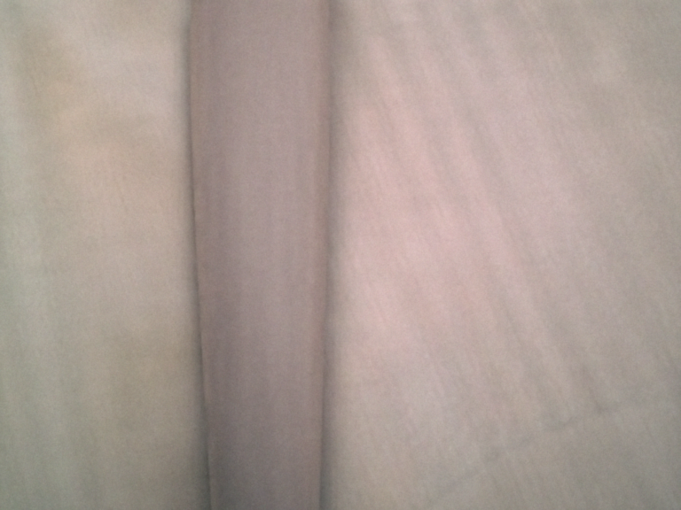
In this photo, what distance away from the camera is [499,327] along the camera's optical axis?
0.378 feet

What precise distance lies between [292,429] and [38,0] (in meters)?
0.089

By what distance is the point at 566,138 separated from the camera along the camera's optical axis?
0.122 m

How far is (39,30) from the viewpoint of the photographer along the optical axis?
124 millimetres

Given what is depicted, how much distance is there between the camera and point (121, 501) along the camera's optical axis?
110 millimetres

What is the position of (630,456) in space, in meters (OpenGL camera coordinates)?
(0.046, -0.032, -0.112)

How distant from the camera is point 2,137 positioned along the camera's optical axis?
4.75 inches

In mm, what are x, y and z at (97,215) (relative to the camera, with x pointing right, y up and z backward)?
(-41, 7, -118)

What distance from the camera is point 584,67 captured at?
0.407 feet

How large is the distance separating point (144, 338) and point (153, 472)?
0.069 ft

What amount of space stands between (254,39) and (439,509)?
0.077m

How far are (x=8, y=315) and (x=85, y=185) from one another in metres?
0.025

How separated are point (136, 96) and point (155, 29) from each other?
0.042 ft

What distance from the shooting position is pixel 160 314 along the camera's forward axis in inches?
4.53

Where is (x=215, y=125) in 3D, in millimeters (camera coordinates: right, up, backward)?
(-19, 19, -104)

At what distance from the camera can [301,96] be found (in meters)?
0.103

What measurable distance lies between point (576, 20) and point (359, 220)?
0.176 ft

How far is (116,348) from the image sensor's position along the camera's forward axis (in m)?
0.114
